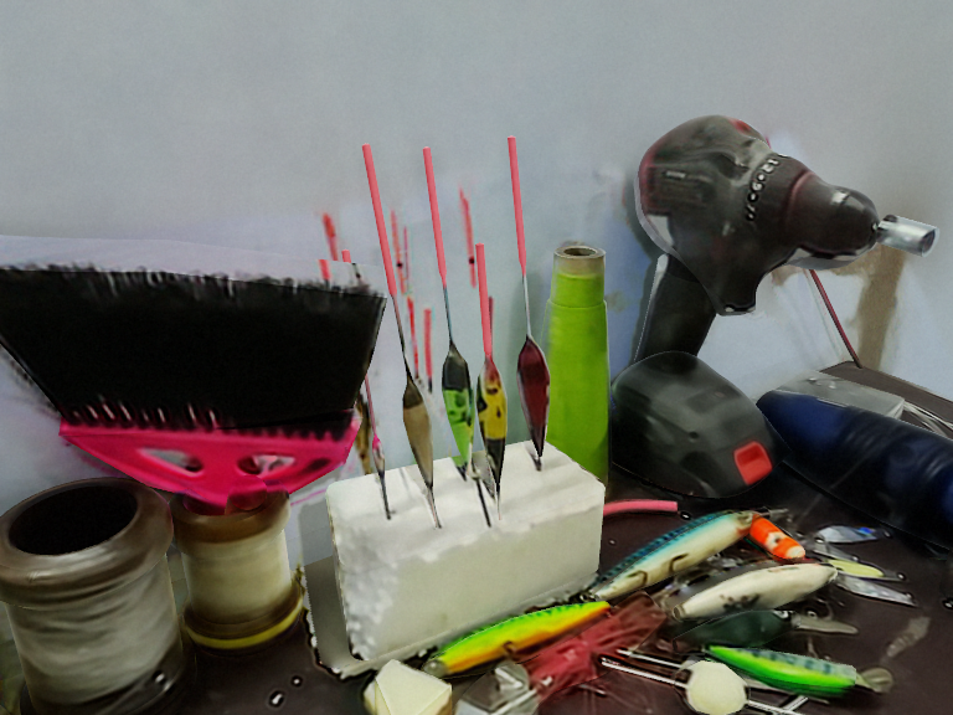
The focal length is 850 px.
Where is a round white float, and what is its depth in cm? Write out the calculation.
Pixel: (711, 683)
Edges: (700, 711), (707, 661)
Size in pixels = sqrt((707 - 700)^2 + (711 - 661)^2) = 50 px
Actual size ≈ 2.2 cm
Distance from the camera = focal length * actual size / size in pixels = 850 * 2.2 / 50 = 37.4 cm
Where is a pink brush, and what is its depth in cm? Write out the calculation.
Pixel: (266, 391)
Edges: (8, 353), (360, 397)
Size in pixels = sqrt((360 - 8)^2 + (397 - 353)^2) = 355 px
Actual size ≈ 14.9 cm
Distance from the camera = focal length * actual size / size in pixels = 850 * 14.9 / 355 = 35.7 cm
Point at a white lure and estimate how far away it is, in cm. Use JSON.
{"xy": [737, 589], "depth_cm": 44.7}
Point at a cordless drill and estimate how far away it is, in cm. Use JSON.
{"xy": [720, 258], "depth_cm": 50.0}
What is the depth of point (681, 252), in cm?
52.8
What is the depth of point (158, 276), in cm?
33.5
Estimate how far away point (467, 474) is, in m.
0.47
